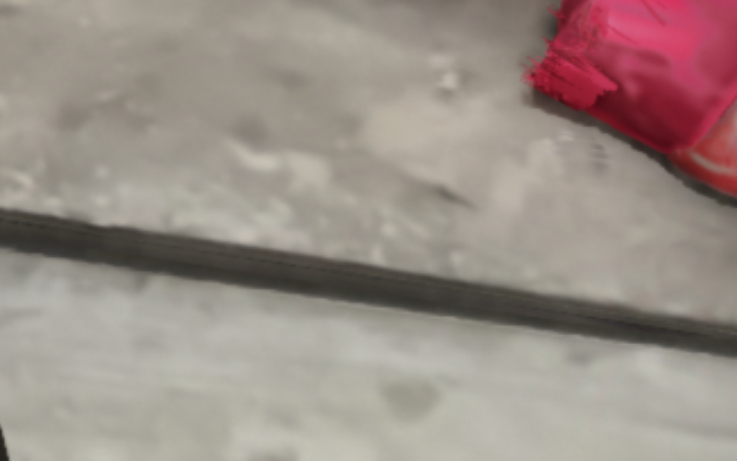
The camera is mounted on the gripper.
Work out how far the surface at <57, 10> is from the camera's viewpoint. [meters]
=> 0.406 m
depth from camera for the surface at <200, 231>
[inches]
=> 15.0 in
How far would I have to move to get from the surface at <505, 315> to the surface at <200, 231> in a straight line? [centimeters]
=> 9.0 cm
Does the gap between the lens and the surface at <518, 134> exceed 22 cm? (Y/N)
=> Y
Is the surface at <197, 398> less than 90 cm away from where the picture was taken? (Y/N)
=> Y
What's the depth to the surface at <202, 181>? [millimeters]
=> 384 mm
